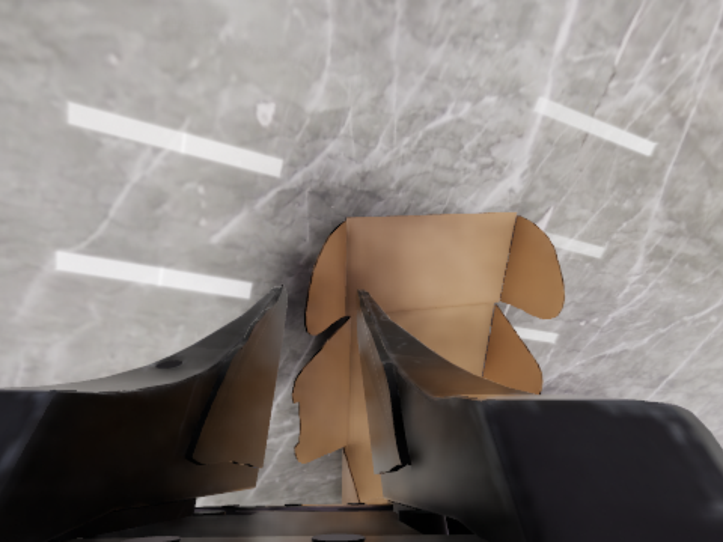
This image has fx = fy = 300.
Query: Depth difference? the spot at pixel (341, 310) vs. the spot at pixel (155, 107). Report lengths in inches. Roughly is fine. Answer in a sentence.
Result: The spot at pixel (341, 310) is 2 in farther back.
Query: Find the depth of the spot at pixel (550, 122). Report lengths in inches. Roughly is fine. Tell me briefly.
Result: About 7 in from the camera.
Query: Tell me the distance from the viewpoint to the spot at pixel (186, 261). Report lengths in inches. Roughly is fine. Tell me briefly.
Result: Maybe 6 in.
